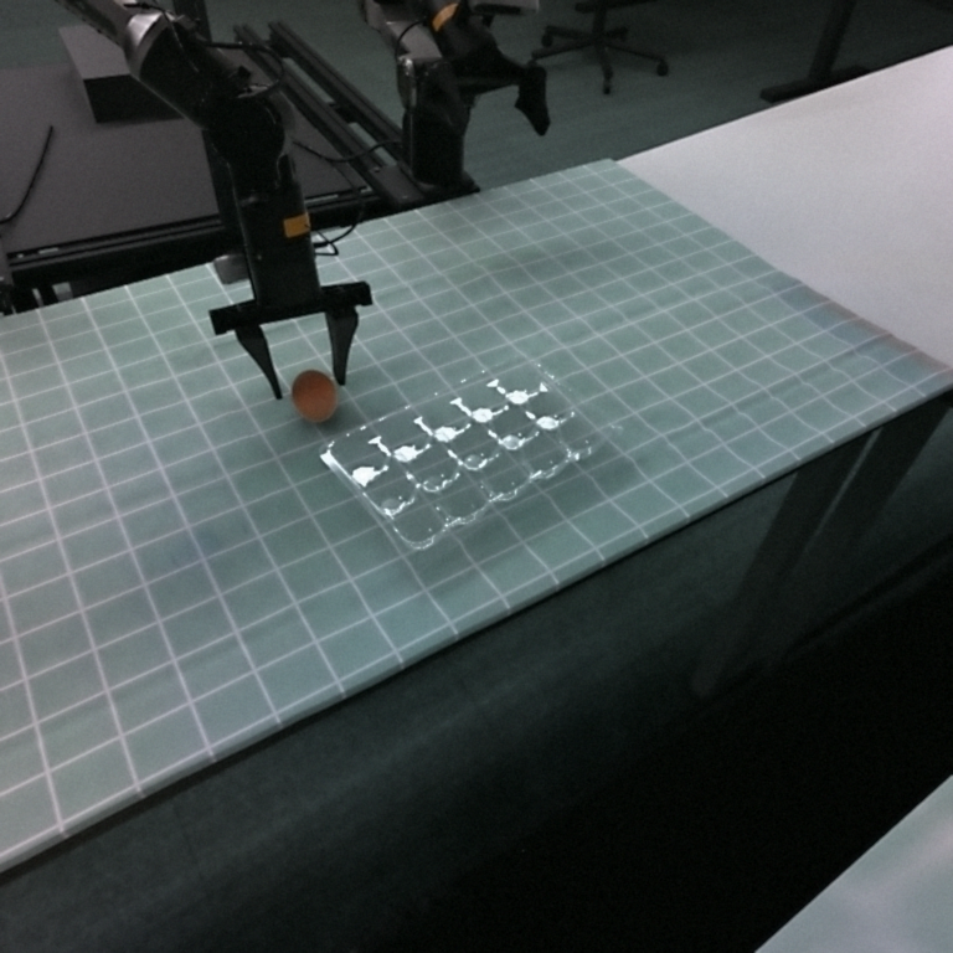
The width of the brown egg at column 312, row 395 is forty-two millimetres.
The distance between the lens and the clear egg tray is six hundred fifty-nine millimetres.
The range from the camera to the brown egg at column 312, row 395 is seven hundred one millimetres.
